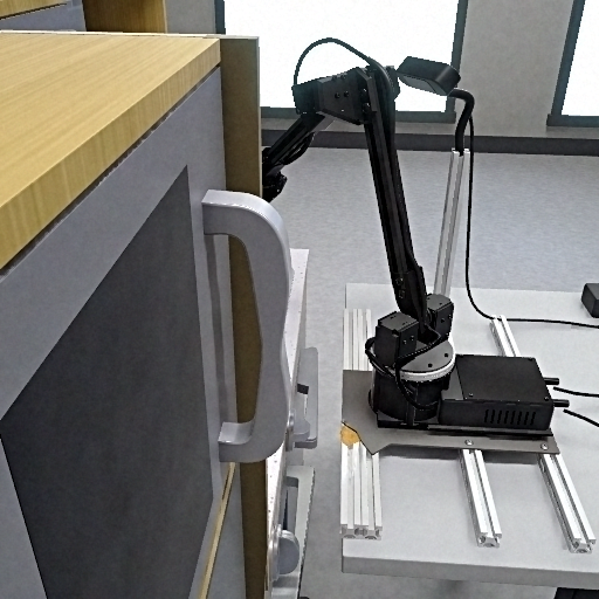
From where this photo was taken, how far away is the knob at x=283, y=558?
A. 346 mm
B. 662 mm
B. 662 mm
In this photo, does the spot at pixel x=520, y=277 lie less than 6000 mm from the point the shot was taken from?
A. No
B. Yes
B. Yes
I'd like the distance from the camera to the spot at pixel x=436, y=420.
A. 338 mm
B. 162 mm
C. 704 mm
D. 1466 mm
C. 704 mm
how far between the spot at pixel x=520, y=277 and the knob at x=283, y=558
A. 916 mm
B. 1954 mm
B. 1954 mm
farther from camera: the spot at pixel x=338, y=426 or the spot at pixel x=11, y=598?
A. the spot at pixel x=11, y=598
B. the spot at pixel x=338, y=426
B. the spot at pixel x=338, y=426
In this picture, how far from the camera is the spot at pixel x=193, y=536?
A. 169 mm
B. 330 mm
B. 330 mm
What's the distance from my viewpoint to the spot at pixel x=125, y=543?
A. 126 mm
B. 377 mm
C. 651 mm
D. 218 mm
D. 218 mm
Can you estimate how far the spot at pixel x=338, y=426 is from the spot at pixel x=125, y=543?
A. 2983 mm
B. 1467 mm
B. 1467 mm
